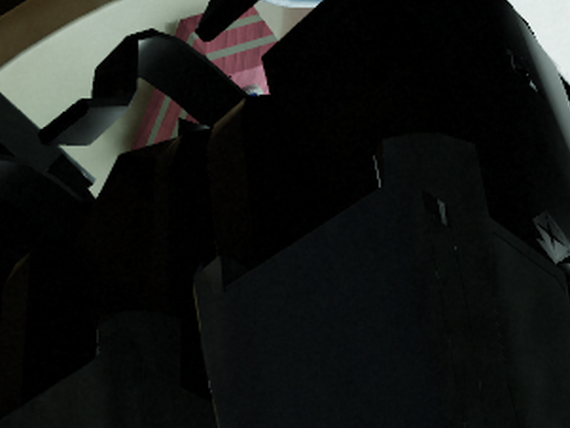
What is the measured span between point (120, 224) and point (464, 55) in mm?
29

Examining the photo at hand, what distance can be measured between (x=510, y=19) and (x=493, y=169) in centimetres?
1.8

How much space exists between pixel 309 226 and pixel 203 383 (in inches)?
0.40

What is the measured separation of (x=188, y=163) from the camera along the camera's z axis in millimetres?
88

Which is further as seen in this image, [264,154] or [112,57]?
[112,57]

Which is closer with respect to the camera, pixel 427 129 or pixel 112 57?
pixel 427 129

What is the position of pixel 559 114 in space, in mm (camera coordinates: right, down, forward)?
(15, -5, 80)

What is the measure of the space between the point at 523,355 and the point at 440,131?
0.013m

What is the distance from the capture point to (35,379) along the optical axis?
87mm

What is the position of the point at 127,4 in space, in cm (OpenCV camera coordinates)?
(-5.2, -6.9, 47.5)

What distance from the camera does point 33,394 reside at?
8.6 cm

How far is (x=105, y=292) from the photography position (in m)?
0.089

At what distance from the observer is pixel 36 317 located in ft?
0.296

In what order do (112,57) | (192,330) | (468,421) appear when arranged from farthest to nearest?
(112,57), (192,330), (468,421)

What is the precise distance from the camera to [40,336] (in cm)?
9.0

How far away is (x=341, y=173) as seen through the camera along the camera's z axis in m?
0.076

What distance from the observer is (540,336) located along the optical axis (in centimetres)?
6.2

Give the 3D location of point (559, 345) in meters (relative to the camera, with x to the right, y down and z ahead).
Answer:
(0.012, 0.006, 0.063)

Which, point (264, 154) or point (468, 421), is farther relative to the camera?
point (264, 154)

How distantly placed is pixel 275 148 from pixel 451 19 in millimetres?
14

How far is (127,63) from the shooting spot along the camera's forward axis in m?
0.102

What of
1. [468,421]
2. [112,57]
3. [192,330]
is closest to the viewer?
[468,421]
